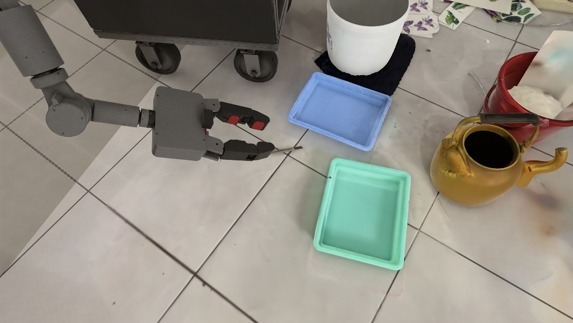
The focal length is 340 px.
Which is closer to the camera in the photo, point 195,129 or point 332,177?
point 195,129

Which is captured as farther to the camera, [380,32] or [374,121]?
[374,121]

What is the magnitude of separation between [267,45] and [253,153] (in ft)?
0.947

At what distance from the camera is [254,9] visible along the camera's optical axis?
2.616 feet

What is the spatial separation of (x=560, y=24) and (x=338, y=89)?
86.6 centimetres

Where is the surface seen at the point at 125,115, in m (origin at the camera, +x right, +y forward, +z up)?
(-0.352, 0.739, 0.099)

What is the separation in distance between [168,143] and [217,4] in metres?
0.348

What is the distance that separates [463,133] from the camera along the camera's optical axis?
33.34 inches

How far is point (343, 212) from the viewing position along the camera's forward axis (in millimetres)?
908

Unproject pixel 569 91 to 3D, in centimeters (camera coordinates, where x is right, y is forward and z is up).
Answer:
(76.8, 91.9, 19.0)

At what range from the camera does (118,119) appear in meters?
0.736

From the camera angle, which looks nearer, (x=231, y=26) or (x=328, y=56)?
(x=231, y=26)

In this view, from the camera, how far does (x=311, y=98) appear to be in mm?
1101

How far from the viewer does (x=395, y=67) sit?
3.768ft

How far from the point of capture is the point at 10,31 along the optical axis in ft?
1.864

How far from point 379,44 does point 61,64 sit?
804 mm

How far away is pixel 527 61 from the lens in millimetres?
937
